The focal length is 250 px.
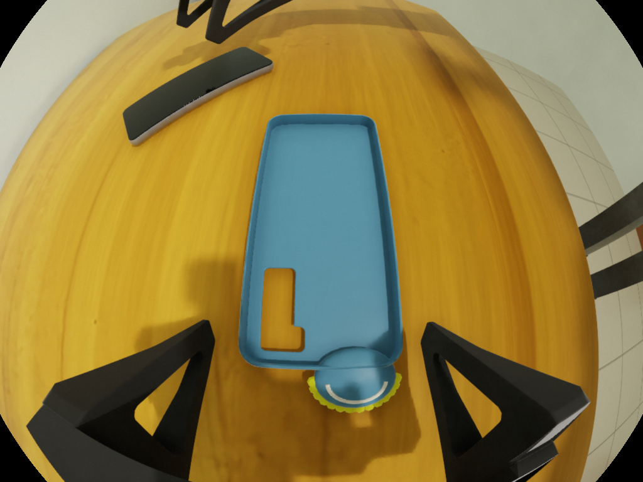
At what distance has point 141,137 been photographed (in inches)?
6.76

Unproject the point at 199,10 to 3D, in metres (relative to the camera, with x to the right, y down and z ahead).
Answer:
(-0.130, -0.246, 0.165)

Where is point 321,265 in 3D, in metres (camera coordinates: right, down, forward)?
(0.000, 0.013, 0.133)

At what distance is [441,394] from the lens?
3.25 inches

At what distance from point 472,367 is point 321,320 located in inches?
2.97

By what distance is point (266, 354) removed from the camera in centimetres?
11.5

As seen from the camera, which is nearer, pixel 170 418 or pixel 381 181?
pixel 170 418

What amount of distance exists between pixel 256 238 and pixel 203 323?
5.8cm

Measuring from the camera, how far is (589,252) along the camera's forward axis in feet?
0.994

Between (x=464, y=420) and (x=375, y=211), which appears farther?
(x=375, y=211)

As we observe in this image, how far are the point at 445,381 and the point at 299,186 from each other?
13.3 centimetres

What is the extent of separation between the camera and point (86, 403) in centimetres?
3.1

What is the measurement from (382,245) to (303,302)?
0.175 ft

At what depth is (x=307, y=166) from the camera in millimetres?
160

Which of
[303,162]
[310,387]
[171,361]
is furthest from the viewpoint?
[303,162]

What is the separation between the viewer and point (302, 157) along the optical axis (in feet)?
0.535

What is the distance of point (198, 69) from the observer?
208 millimetres
